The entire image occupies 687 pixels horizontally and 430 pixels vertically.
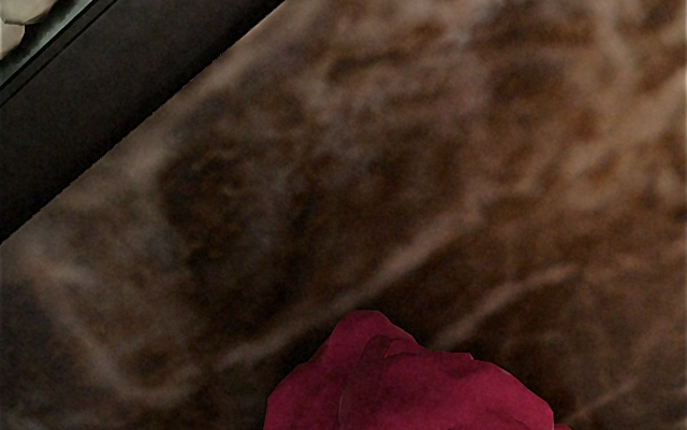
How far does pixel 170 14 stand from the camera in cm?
6.6

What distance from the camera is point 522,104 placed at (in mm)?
70

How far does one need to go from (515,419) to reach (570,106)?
0.031m

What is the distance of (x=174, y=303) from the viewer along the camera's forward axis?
0.078 metres

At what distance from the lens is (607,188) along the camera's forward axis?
2.91 inches

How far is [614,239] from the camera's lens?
76 millimetres

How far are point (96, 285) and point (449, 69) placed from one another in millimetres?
42

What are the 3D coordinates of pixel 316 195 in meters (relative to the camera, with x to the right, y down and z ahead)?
(-0.003, -0.002, 0.073)

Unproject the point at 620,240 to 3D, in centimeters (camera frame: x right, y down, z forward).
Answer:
(2.9, 0.3, 7.6)

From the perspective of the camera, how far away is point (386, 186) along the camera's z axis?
7.3 centimetres

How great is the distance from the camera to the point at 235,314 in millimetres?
79

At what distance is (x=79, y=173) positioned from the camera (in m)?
0.073

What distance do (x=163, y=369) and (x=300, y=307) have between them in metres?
0.017

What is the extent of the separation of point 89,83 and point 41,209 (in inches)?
0.58

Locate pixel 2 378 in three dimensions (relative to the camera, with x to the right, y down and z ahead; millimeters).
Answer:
(-38, 18, 82)

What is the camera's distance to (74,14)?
0.243 ft
